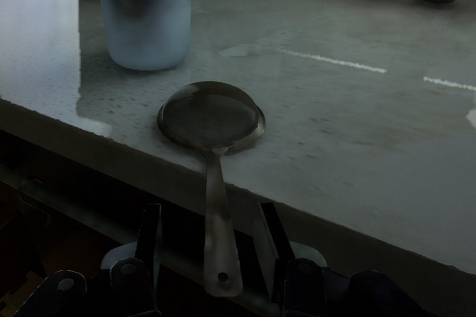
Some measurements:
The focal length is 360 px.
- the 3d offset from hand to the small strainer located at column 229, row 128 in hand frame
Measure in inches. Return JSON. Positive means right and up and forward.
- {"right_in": 0.7, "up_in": 0.4, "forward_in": 3.3}
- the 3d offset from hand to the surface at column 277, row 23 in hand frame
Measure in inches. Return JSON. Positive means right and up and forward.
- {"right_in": 4.1, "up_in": 2.0, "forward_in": 13.2}
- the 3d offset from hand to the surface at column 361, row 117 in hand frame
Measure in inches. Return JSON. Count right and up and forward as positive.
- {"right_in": 4.8, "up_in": 0.2, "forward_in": 4.7}
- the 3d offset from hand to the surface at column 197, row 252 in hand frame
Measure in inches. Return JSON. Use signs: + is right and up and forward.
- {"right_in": 0.0, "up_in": -4.1, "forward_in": 3.7}
